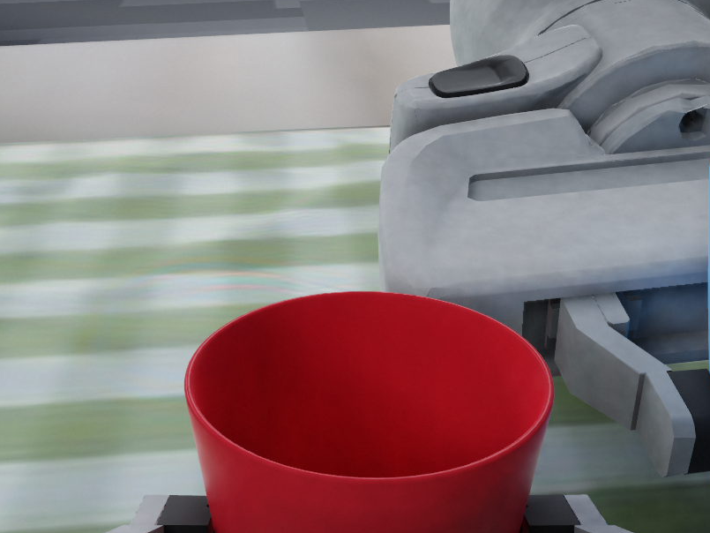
**What's the distance from my viewpoint to point <215, 210>?**
~50.8 centimetres

**distance camera point <402, 435>**
~21.1 centimetres

**How much distance separates the camera from point <303, 38>?**
~88.9 centimetres

**From where this photo was taken, how far away is point <307, 52>?**
~83.8 centimetres

